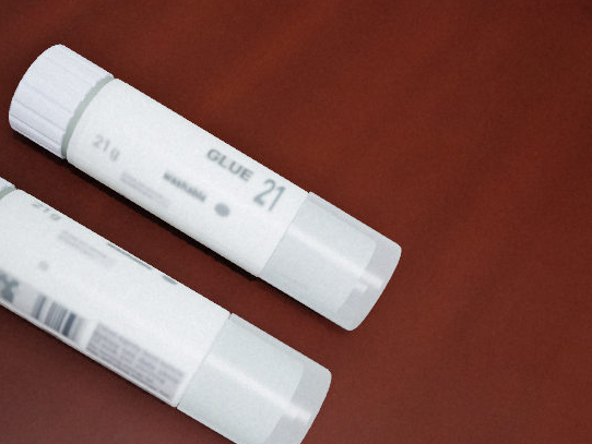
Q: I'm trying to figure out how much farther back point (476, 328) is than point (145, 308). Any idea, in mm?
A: 47
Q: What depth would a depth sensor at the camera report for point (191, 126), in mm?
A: 197
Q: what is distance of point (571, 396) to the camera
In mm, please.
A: 217
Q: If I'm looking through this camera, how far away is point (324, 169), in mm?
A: 228
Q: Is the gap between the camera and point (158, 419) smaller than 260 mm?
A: Yes.
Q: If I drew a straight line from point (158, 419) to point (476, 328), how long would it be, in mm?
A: 85
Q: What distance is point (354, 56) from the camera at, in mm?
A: 249
